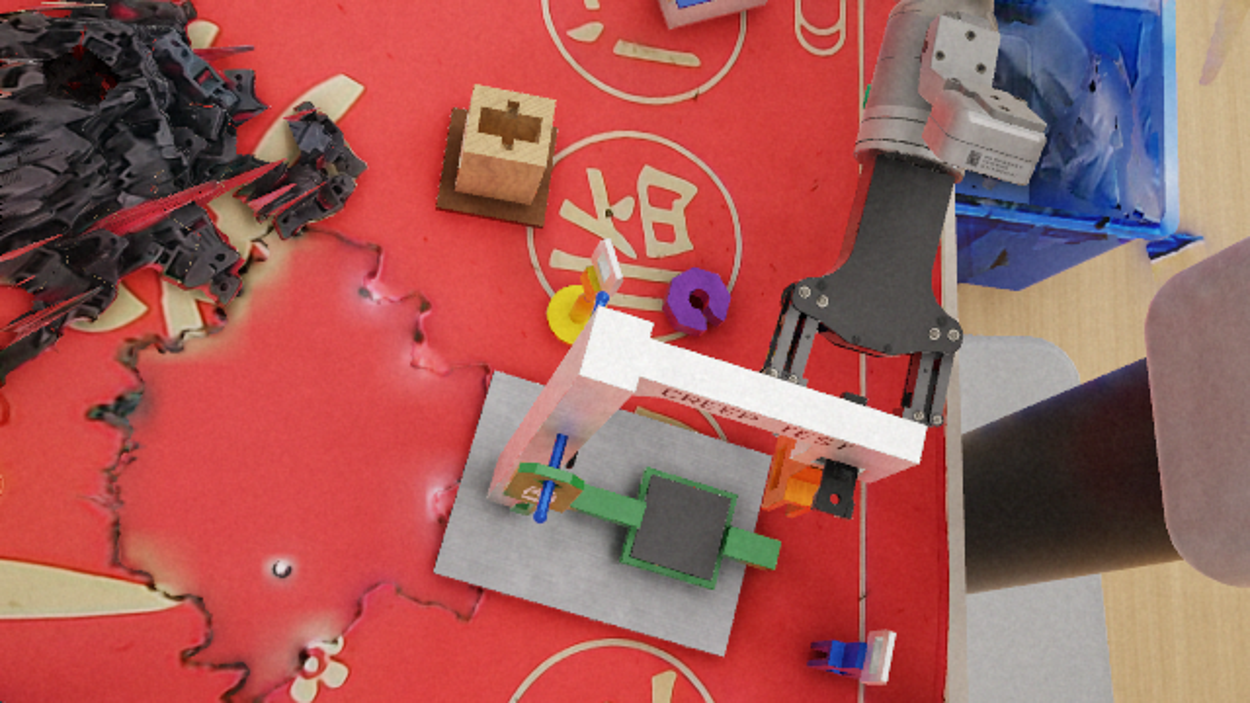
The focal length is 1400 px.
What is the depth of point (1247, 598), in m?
1.813
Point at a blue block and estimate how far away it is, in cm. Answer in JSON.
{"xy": [875, 662], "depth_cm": 80.5}
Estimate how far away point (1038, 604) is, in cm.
148.8
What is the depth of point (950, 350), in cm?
70.0
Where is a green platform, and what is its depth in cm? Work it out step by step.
Location: (696, 518)
Opposite edges: (660, 573), (688, 480)
Span in the image = √((688 - 660)² + (573 - 480)²) = 97 px
True span ≈ 6.0 cm
Distance from the camera = focal length · true span / span in the image = 1400 · 6.0 / 97 = 86.6 cm
